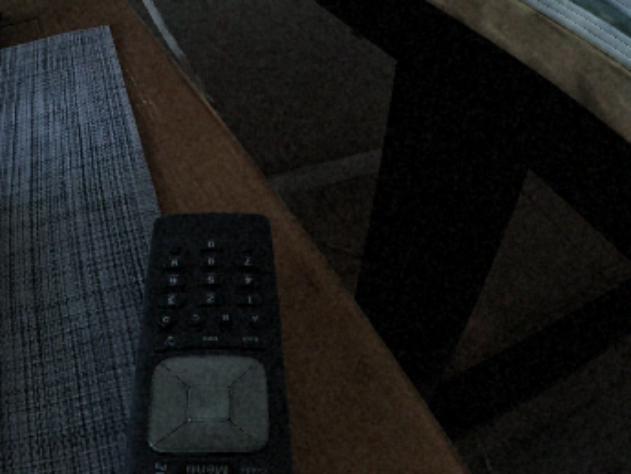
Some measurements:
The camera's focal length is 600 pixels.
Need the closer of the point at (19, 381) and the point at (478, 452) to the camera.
the point at (19, 381)
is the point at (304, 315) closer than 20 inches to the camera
yes
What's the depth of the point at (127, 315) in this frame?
roughly 9.5 inches
